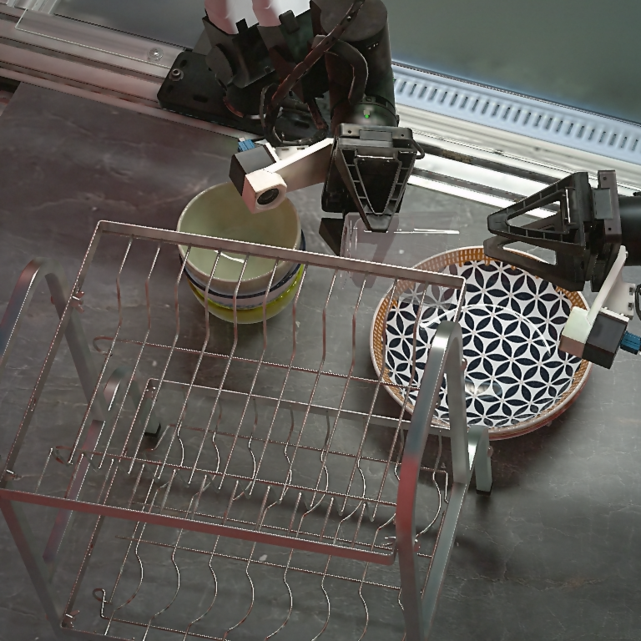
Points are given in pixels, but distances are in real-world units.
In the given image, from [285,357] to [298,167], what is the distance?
0.254 meters

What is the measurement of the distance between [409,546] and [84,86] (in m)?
0.868

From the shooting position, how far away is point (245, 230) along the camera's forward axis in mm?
2047

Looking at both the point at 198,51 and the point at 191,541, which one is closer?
the point at 191,541

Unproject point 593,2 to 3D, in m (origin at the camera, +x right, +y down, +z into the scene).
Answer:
(0.279, -0.325, 2.236)

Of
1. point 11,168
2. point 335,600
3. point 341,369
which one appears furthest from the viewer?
point 11,168

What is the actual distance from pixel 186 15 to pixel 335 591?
0.685 metres

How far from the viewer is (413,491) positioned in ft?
4.916

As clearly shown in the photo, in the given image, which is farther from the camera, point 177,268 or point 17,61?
point 17,61

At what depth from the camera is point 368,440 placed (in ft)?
6.490

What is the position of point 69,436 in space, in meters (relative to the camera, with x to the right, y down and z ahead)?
(-0.230, 0.106, 2.007)

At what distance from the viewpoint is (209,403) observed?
2014mm

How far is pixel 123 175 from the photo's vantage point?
85.36 inches

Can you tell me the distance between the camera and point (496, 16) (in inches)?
88.07

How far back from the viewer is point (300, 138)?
85.03 inches

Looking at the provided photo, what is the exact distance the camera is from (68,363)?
205.1 cm

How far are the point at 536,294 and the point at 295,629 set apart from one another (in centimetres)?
39.0
